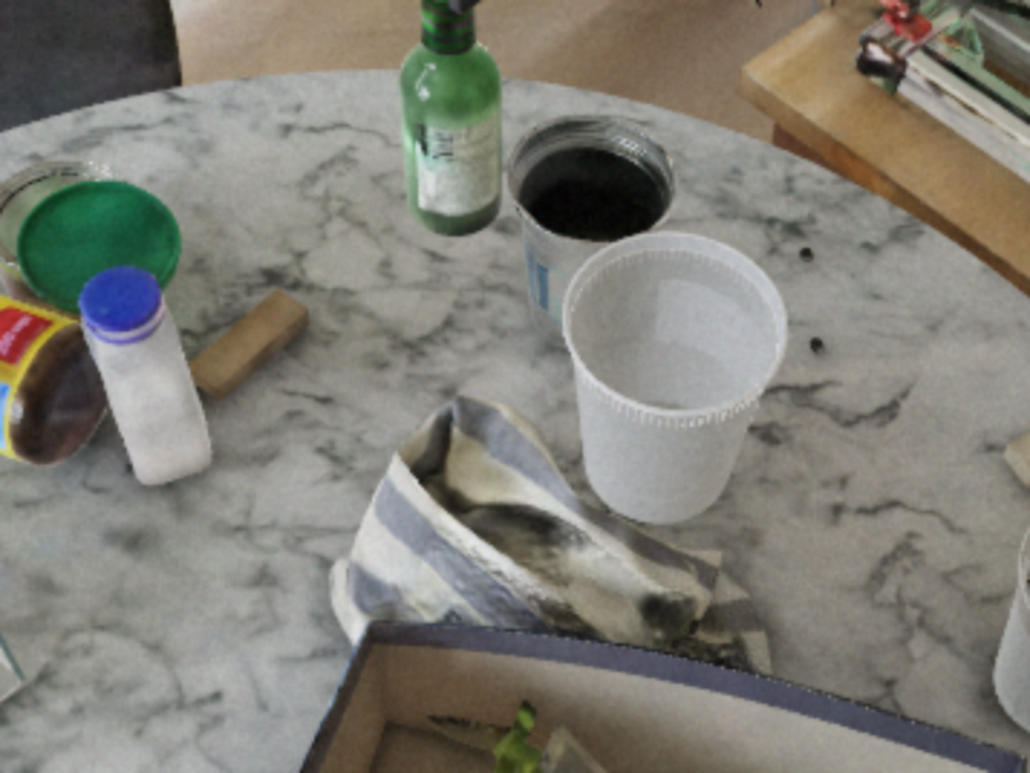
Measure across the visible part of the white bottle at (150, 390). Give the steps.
True size: about 4.2 cm
Endpoints: (109, 405), (191, 377)
Size in the image = sqrt((191 - 109)^2 + (405 - 377)^2) = 87 px
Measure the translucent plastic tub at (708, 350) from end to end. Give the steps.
True size: about 16.2 cm
Endpoints: (597, 495), (713, 239)
Size in the image = sqrt((713 - 597)^2 + (495 - 239)^2) = 281 px
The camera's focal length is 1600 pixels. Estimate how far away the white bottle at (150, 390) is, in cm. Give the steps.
Distance from the camera = focal length * true size / size in the image = 1600 * 4.2 / 87 = 77.2 cm
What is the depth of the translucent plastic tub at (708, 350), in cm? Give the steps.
Distance from the camera = focal length * true size / size in the image = 1600 * 16.2 / 281 = 92.2 cm
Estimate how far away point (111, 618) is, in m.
0.842
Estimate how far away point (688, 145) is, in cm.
108.9
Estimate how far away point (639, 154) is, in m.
0.932
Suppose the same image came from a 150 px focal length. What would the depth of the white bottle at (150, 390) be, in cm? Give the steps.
Distance from the camera = focal length * true size / size in the image = 150 * 4.2 / 87 = 7.2 cm
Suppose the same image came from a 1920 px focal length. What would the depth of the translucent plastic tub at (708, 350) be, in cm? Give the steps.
Distance from the camera = focal length * true size / size in the image = 1920 * 16.2 / 281 = 110.7 cm
